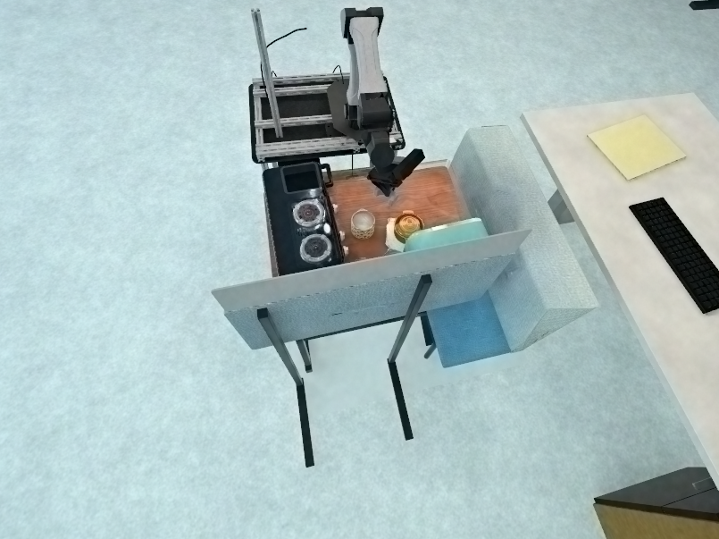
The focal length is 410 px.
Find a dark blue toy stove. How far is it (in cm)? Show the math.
Position in the image: (285, 194)
Opposite edges: (269, 223), (333, 212)
Size in pixels = sqrt((333 - 269)^2 + (223 - 212)^2) = 65 px
Physical size ≈ 17.9 cm
Distance = focal length * physical size / size in pixels = 410 * 17.9 / 65 = 112.9 cm
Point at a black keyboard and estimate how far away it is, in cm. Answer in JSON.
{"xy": [652, 212], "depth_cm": 127.4}
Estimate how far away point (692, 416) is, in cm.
98.9
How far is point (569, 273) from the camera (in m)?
1.071
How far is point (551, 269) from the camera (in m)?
1.094
